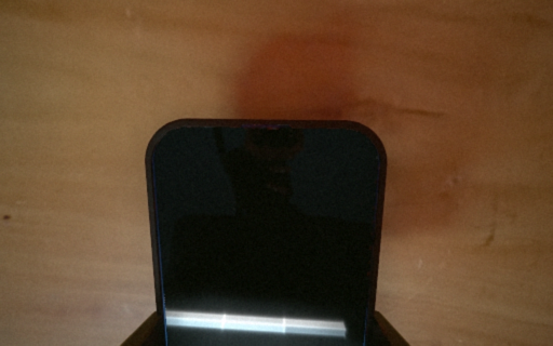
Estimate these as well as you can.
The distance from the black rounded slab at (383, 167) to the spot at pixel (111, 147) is 0.117 metres.
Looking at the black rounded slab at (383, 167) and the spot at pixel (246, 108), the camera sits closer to the black rounded slab at (383, 167).
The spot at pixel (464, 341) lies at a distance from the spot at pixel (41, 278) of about 0.216 metres.
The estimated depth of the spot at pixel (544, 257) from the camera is 0.124 metres.
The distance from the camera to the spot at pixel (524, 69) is 0.111 metres.
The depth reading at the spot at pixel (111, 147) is 0.119 metres.
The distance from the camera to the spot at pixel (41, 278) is 0.129 metres.
